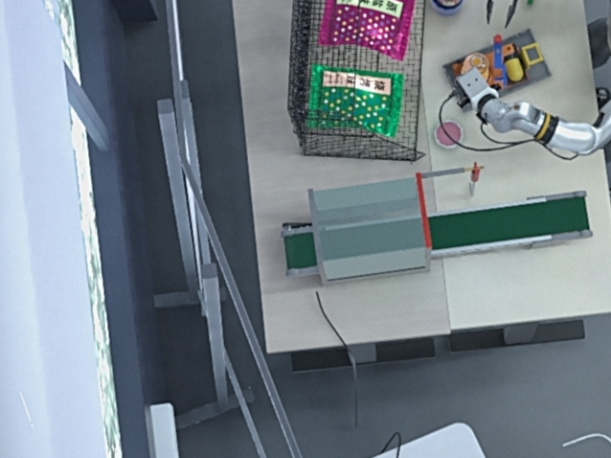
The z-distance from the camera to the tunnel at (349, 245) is 4.40 m.
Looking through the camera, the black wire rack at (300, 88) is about 4.62 m away.
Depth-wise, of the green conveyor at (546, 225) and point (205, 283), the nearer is point (205, 283).
